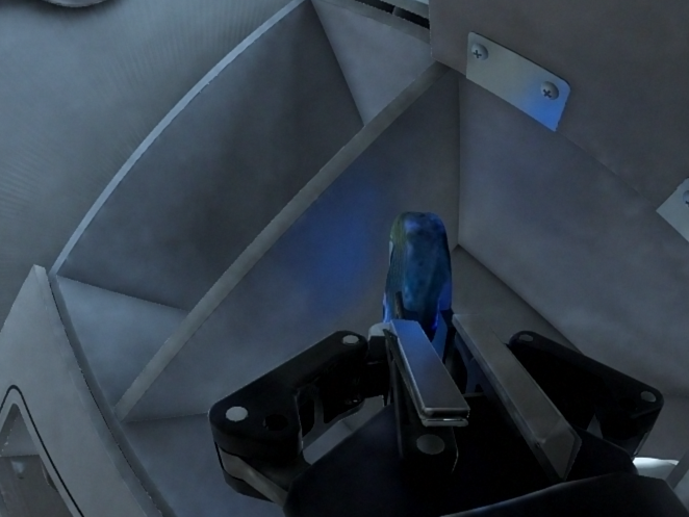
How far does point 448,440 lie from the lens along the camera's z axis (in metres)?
0.07

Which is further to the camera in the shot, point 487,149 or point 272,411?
point 487,149

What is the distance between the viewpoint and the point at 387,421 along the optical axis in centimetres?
8.4

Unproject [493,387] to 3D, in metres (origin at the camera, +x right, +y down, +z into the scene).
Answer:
(0.037, 0.032, 0.084)

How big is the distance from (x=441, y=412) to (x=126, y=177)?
209mm

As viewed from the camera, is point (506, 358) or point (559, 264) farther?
point (559, 264)

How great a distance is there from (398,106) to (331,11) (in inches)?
3.86

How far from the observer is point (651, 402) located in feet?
0.25

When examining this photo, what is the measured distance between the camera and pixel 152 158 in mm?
197

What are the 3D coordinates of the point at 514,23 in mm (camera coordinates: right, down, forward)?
(57, -80, 99)

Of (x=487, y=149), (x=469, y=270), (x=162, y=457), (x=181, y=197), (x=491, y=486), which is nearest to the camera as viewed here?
(x=491, y=486)

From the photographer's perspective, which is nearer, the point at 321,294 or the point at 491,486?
the point at 491,486

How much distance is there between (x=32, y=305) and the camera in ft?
0.56

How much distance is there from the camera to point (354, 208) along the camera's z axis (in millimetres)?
178

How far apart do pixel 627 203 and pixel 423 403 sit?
0.443 feet

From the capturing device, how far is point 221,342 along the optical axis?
172mm

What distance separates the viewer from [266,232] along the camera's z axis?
151mm

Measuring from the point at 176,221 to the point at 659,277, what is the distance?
0.984 ft

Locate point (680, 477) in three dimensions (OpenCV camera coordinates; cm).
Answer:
(11.4, 7.6, 7.4)

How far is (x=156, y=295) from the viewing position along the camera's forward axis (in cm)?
27.9

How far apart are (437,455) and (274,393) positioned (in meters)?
0.04

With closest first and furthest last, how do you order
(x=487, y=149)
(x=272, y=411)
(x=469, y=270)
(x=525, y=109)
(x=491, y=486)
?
(x=491, y=486) → (x=272, y=411) → (x=525, y=109) → (x=487, y=149) → (x=469, y=270)

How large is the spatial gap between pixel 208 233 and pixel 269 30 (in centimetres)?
15.8
